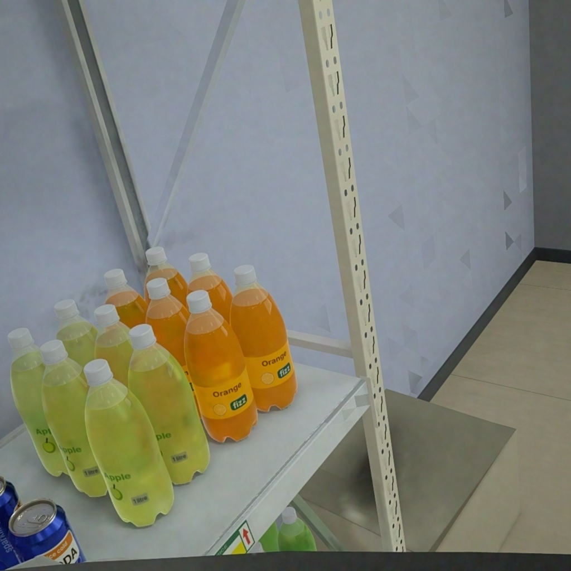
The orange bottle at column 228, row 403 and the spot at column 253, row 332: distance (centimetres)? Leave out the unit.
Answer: 11
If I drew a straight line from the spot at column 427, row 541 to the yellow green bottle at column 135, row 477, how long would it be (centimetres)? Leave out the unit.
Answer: 98
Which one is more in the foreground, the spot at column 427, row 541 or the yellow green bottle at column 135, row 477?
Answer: yellow green bottle at column 135, row 477
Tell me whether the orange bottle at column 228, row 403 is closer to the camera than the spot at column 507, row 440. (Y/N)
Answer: Y
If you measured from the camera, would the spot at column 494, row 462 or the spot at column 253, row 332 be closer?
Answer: spot at column 253, row 332
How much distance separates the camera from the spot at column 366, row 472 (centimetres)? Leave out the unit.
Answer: 182
